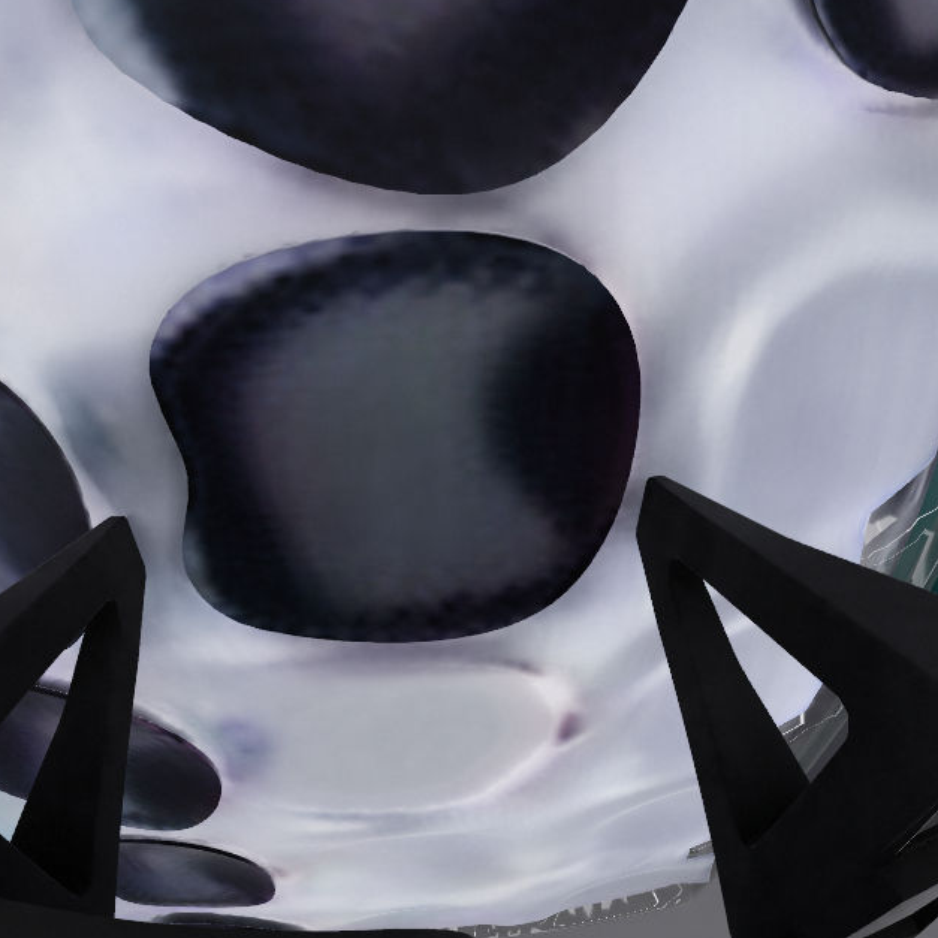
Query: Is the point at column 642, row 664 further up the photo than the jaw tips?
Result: No.
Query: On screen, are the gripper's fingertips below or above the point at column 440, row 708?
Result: In the picture, the gripper's fingertips are above the point at column 440, row 708.
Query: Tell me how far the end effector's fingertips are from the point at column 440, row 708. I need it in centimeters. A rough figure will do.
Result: Close to 7 cm.
